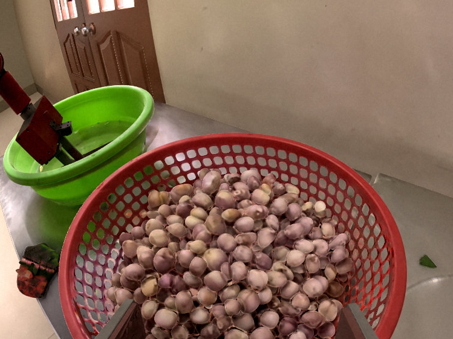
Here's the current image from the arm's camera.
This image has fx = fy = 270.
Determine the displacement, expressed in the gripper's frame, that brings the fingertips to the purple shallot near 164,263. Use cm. 9.4 to the left; 7.5 down; 17.6 forward
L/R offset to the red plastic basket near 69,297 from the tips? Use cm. 17.5 to the left
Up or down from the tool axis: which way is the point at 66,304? down
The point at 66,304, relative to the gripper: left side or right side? left
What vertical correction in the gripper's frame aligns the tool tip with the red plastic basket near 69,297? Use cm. 8.5 down
